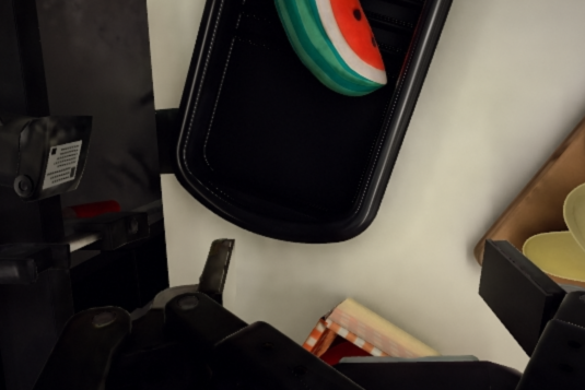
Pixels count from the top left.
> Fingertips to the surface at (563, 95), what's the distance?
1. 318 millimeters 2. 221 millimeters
2
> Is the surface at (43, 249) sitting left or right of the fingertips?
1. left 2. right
1
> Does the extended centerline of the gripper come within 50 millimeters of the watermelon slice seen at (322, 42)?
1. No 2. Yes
1
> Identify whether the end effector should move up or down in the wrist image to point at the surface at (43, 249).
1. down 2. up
1
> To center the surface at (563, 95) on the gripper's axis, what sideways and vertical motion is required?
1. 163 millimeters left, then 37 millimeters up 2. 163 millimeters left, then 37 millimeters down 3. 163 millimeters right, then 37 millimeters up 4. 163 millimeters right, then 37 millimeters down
3
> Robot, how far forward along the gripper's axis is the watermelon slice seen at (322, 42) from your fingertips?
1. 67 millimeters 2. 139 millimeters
2
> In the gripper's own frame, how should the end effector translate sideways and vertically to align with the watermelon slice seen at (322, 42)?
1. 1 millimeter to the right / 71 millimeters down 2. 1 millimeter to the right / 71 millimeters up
2
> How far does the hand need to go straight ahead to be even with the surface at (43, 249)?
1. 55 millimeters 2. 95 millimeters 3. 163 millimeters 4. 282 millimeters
2
